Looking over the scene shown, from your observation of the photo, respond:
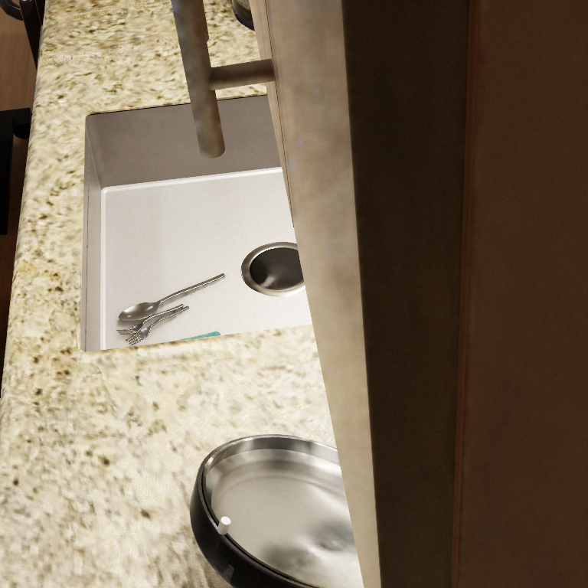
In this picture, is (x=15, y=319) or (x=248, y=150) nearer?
(x=15, y=319)

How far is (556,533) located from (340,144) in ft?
0.42

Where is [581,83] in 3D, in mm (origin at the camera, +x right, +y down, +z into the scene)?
(45, -33, 166)

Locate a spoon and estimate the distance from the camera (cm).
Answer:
(135, 314), 147.7 cm

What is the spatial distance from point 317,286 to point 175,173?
4.384 ft

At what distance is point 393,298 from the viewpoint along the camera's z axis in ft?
0.65

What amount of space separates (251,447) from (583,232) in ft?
2.86

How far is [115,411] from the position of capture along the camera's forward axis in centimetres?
117.4

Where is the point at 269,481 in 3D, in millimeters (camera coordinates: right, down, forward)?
(-24, 186, 1053)

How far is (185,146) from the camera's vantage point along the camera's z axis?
5.359 feet

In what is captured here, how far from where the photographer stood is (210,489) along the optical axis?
0.96 meters

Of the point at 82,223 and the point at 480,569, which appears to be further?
the point at 82,223

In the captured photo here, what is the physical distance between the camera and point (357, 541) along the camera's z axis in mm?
358

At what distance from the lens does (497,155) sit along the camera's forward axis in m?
0.17

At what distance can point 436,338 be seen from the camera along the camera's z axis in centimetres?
20.7

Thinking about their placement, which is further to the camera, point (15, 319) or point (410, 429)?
point (15, 319)

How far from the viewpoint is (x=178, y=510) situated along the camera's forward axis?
42.52 inches

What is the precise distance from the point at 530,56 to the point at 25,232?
50.77 inches
